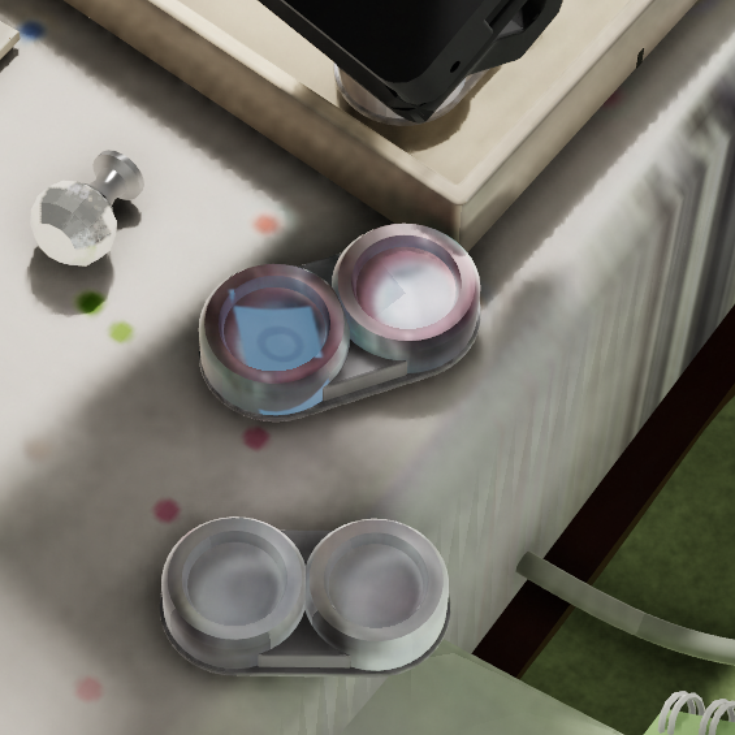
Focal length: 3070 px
Taking depth into account, the grey-white cable @ (712, 643) and the crystal knob @ (72, 220) are 7.6 in apart.
A straight line from the spot at pixel (397, 285) to the spot at pixel (644, 345) would be 4.1 in long.
In camera coordinates, the grey-white cable @ (712, 643) has a depth of 28.4 in.
In this image, the depth of the crystal knob @ (72, 220) is roughly 24.8 in.
distance from the spot at pixel (437, 362) to the spot at pixel (7, 63) is roughly 4.8 in
The z-distance from the camera to the spot at pixel (354, 484) is 24.4 in.
The camera sees the spot at pixel (437, 362) at a depth of 24.8 in.
